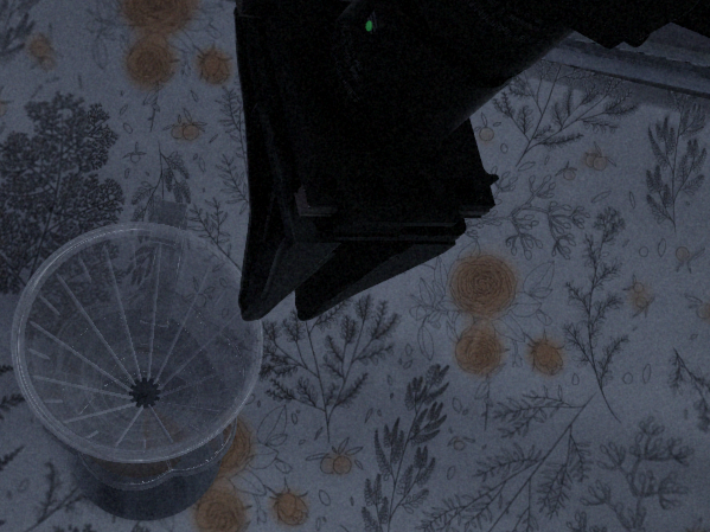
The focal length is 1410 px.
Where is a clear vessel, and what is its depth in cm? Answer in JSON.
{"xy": [183, 283], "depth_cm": 62.4}
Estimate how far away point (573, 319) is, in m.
0.825
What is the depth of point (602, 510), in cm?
79.5
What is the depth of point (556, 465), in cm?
80.1
